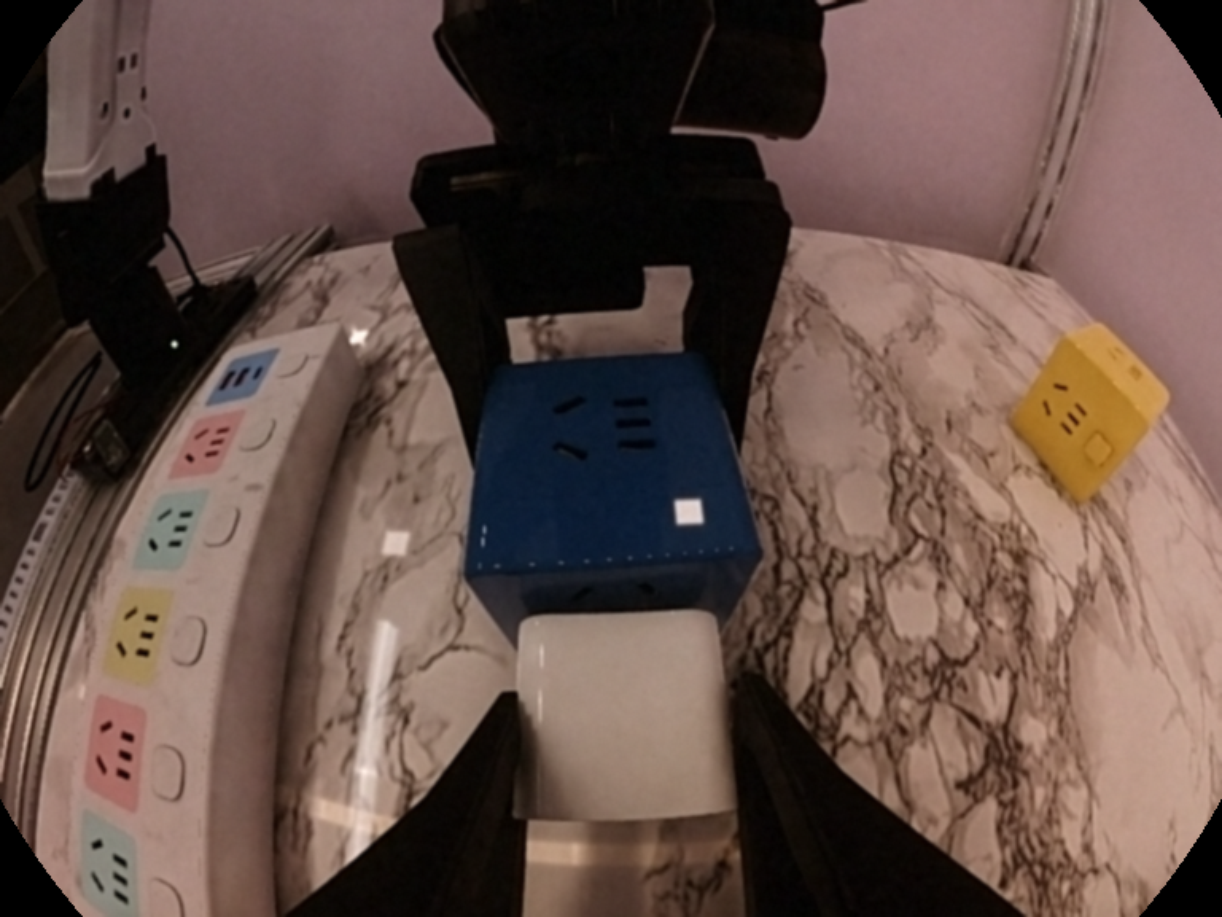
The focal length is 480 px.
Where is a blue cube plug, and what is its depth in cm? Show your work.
Pixel: (557, 535)
Edges: (469, 511), (747, 489)
Size in the image = sqrt((747 - 469)^2 + (511 - 489)^2) = 279 px
Actual size: about 5.6 cm
Distance = focal length * actual size / size in the image = 480 * 5.6 / 279 = 9.6 cm
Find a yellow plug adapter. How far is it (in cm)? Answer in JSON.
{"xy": [1100, 397], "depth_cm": 13.0}
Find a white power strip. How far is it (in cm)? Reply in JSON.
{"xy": [212, 659], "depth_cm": 9.5}
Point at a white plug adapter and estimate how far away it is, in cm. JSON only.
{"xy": [624, 742], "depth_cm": 7.7}
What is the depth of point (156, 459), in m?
0.19
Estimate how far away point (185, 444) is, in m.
0.15
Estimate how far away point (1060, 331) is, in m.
0.25
